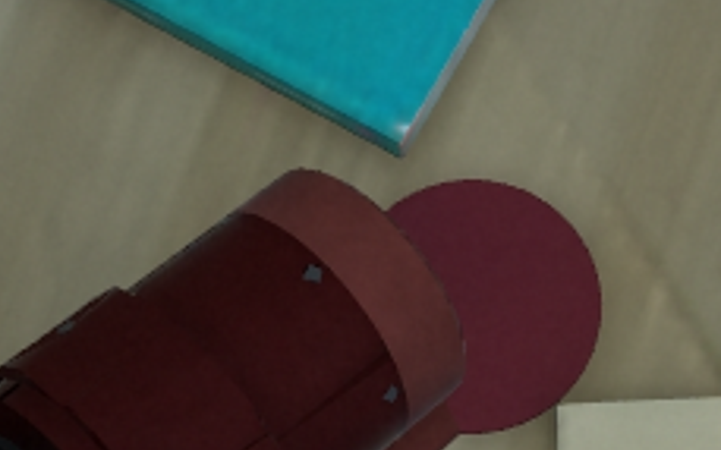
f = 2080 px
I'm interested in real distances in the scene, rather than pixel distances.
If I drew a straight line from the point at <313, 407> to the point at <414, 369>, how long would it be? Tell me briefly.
Around 2.2 cm.
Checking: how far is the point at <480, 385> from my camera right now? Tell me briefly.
The point at <480, 385> sits about 70.1 cm away.
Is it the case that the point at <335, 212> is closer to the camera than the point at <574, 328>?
Yes.
